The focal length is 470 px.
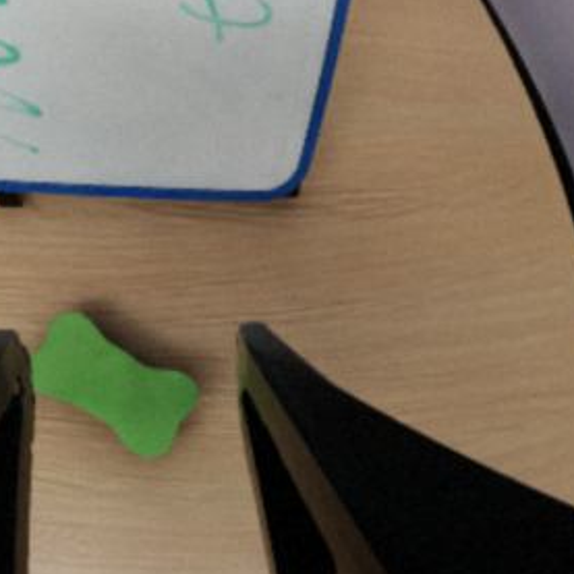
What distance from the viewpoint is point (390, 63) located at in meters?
0.29

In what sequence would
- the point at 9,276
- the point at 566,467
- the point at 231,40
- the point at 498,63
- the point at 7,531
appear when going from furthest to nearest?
the point at 498,63
the point at 566,467
the point at 9,276
the point at 231,40
the point at 7,531

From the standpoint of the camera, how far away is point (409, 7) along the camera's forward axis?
1.014 ft

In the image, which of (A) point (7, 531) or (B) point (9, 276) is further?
(B) point (9, 276)

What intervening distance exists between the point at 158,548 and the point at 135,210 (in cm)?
16.5

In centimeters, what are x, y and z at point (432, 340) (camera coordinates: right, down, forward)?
(7.7, 3.1, 24.3)

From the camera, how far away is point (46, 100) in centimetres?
15.1

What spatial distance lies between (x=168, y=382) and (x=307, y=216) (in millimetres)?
111

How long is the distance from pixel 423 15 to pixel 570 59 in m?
0.15

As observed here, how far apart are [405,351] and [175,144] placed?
0.503ft

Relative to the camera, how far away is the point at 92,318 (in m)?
0.20

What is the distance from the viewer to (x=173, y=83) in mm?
162

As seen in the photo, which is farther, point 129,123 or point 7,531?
point 129,123

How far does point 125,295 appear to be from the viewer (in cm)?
21.0

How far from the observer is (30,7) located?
12.3 cm

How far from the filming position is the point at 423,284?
250 mm

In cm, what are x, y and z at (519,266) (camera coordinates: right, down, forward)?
(14.5, -0.4, 27.0)
